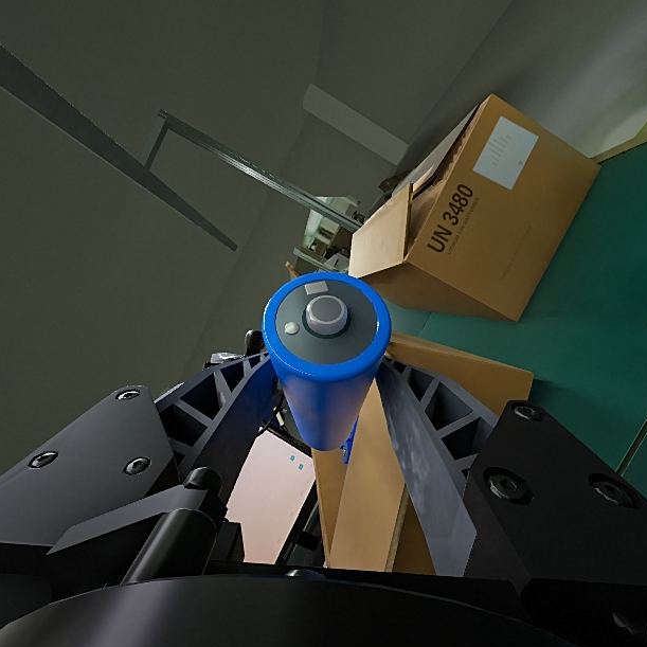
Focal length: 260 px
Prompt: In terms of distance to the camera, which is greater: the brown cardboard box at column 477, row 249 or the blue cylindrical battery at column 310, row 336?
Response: That would be the brown cardboard box.

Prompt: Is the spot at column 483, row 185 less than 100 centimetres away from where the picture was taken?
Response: Yes

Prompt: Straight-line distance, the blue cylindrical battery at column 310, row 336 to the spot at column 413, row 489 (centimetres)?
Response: They're about 4.7 centimetres apart.

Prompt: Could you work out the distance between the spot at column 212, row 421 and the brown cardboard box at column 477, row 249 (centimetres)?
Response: The distance is about 48.8 centimetres.

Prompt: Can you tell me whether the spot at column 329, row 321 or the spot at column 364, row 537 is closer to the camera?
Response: Should be the spot at column 329, row 321.

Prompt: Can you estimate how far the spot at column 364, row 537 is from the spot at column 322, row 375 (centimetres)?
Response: Close to 23.6 centimetres.

